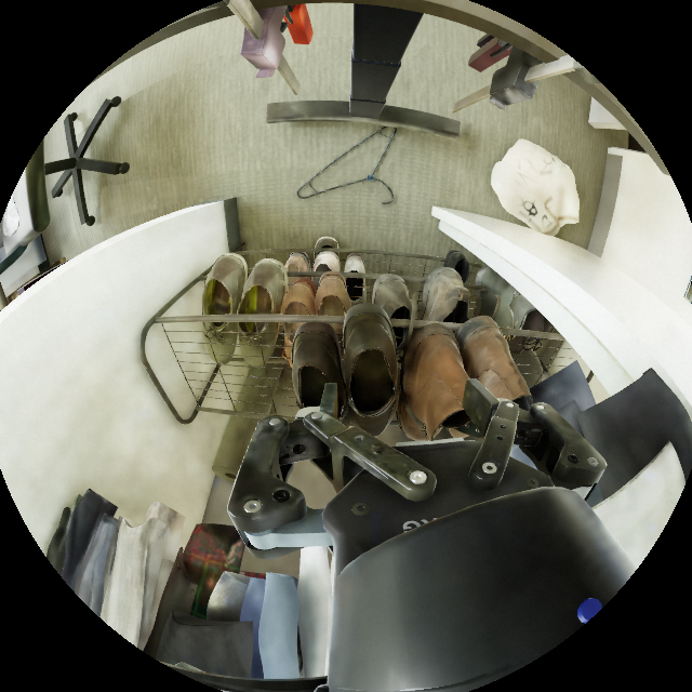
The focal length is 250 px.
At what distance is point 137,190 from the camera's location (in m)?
0.64

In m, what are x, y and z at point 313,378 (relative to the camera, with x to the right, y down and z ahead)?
(-0.059, 0.059, 0.446)

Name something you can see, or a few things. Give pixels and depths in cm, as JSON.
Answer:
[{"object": "dark shirt", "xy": [110, 509], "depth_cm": 19.6}, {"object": "blue hanging shirt", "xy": [284, 593], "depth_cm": 10.7}, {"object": "wire shoe rack", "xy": [218, 318], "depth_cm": 40.6}, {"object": "dark loafer", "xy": [361, 362], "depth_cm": 42.1}]

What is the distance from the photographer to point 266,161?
2.131 feet

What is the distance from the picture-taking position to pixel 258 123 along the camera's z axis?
562 millimetres

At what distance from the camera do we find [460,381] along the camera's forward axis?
12.67 inches

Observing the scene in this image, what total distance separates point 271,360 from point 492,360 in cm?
59.7

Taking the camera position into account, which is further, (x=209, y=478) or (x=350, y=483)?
(x=209, y=478)

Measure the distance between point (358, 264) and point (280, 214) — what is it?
34.0 centimetres

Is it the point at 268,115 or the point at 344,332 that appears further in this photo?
the point at 268,115

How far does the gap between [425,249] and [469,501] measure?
0.90 meters

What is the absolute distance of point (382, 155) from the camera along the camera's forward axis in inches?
24.99

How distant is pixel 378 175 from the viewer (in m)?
0.68

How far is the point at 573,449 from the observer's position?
6.8 centimetres

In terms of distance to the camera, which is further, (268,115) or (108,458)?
(268,115)

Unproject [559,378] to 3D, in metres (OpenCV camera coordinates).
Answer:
(0.345, 0.053, 0.304)

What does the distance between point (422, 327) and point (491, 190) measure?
0.70 metres

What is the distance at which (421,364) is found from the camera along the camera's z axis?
1.243 feet
